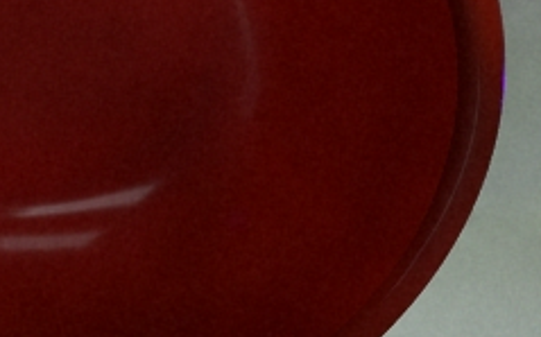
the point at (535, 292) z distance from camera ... 12.5 inches
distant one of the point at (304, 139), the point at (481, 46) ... The point at (304, 139)
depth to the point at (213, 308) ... 8.5 inches
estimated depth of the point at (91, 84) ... 8.0 inches
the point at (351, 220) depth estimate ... 7.8 inches
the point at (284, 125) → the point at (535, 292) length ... 5.9 inches
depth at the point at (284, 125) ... 8.2 inches
